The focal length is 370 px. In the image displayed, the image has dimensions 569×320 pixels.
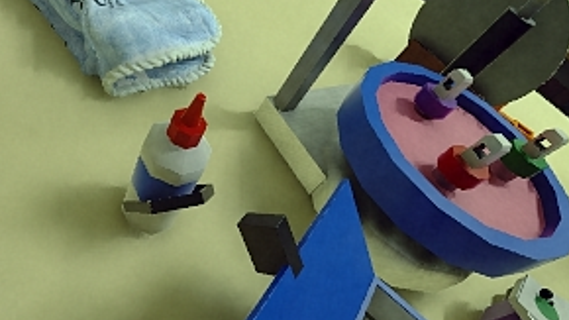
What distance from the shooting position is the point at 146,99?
0.881 feet

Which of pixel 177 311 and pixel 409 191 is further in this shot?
pixel 409 191

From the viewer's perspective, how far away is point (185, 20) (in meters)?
0.281

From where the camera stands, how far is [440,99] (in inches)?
11.18

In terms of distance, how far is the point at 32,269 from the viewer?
163 millimetres

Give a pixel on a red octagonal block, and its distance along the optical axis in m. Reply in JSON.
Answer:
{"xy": [465, 173], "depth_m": 0.234}

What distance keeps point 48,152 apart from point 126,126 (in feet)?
0.183

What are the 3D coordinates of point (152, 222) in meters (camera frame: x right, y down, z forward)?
(-0.075, 0.035, 0.197)

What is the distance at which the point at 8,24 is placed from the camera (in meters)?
0.244

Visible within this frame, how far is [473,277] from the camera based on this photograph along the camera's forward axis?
12.95 inches

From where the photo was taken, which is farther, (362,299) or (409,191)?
(409,191)

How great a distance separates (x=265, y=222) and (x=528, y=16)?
282 millimetres

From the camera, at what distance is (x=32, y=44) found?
9.61 inches

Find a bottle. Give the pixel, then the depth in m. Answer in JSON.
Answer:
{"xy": [185, 158], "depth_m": 0.165}

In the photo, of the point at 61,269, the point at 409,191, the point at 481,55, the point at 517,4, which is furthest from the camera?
the point at 517,4

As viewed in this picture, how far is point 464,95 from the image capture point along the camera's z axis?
32.9 cm

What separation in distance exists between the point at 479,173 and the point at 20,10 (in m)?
0.339

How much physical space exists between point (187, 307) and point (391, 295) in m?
0.106

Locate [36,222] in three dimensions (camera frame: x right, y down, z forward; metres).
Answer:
(-0.133, 0.034, 0.176)

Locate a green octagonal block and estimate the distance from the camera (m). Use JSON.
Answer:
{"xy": [513, 163], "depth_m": 0.278}

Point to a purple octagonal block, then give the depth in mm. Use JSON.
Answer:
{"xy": [442, 101], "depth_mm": 283}
